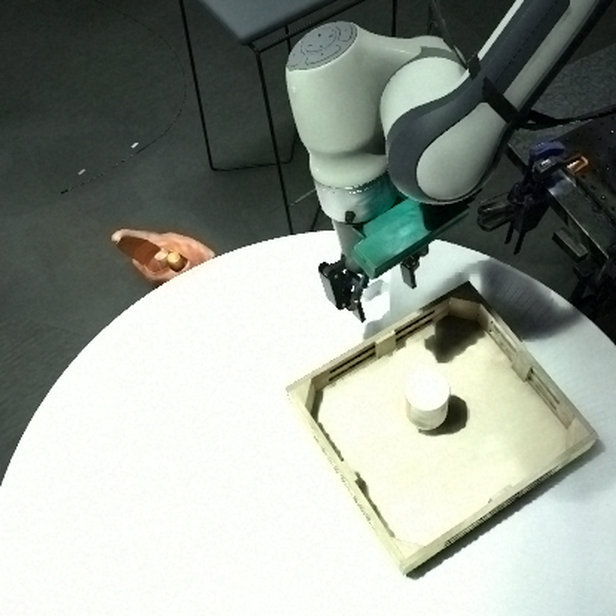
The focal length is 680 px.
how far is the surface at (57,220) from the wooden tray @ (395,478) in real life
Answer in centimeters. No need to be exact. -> 197
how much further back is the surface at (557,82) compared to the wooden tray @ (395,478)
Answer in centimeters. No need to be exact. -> 37
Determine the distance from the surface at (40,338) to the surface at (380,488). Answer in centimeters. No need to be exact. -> 170
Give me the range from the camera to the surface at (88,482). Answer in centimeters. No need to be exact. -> 91
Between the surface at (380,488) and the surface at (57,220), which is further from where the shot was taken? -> surface at (57,220)
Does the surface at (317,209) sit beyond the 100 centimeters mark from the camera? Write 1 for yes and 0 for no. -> 1
